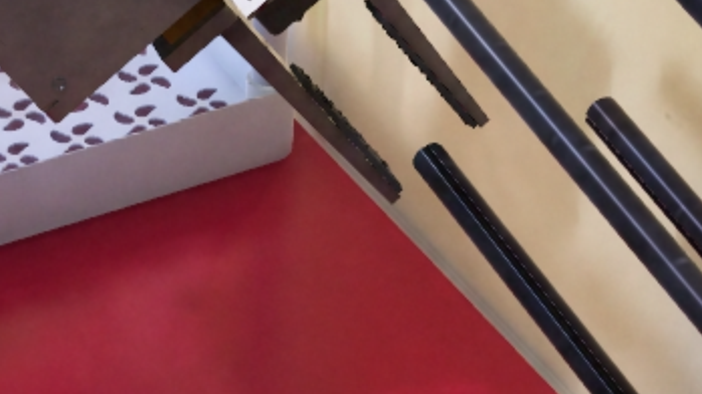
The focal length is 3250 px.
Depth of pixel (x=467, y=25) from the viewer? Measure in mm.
855 millimetres.
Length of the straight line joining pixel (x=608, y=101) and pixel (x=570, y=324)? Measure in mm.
114 millimetres.
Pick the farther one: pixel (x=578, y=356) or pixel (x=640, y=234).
Pixel (x=578, y=356).
